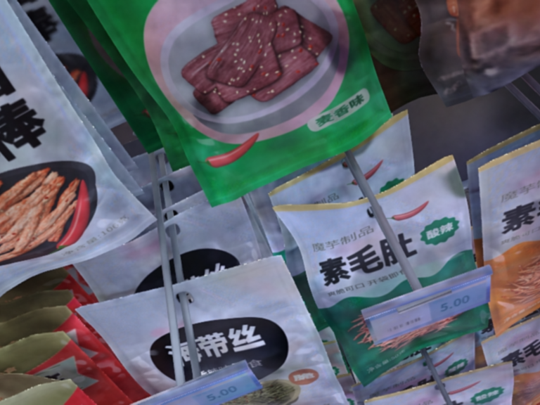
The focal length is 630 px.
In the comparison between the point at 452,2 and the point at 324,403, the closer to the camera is the point at 452,2.
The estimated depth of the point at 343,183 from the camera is 57 cm.
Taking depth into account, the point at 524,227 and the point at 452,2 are 24 cm apart.
